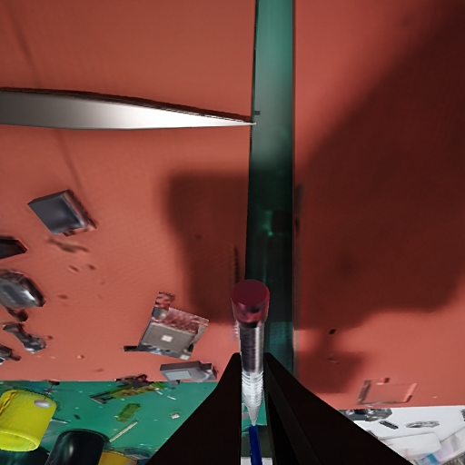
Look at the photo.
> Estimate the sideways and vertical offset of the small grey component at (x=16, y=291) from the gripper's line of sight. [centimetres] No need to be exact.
Left 10 centimetres, then up 3 centimetres.
